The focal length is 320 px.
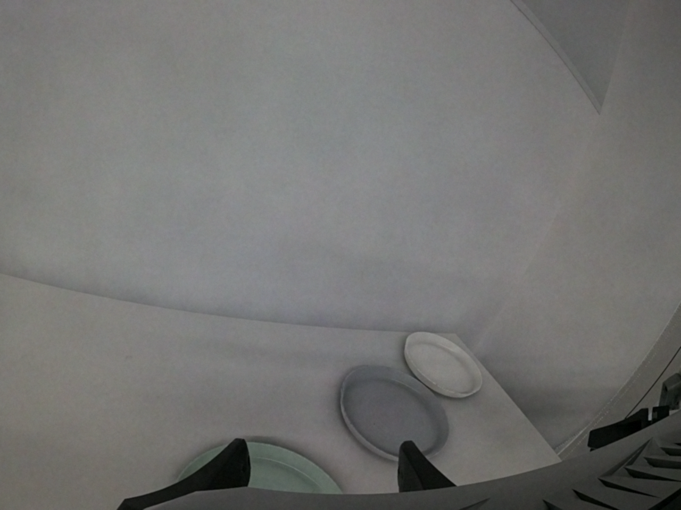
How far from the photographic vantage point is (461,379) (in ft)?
1.94

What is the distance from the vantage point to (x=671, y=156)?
0.42m

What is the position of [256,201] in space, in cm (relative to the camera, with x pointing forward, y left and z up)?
(42.9, 11.7, 7.5)

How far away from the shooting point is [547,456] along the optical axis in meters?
0.44

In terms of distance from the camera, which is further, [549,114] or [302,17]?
[549,114]

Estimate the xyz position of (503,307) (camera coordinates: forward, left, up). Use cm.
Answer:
(80.8, -45.5, -14.8)

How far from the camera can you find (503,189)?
58.5 centimetres

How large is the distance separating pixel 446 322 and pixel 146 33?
801 mm

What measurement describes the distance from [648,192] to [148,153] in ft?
3.12

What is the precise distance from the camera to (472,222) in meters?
0.60

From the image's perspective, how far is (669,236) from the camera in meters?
0.42

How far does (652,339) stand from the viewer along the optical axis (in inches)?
16.83

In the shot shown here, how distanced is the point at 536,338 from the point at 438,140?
1.872 ft

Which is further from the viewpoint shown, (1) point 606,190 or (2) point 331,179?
(1) point 606,190

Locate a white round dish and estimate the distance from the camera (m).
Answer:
(462, 373), 0.610 m

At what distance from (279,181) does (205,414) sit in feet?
1.04

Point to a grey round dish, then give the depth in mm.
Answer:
(391, 405), 459 mm

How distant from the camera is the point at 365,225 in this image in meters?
0.51

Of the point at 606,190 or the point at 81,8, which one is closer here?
the point at 81,8
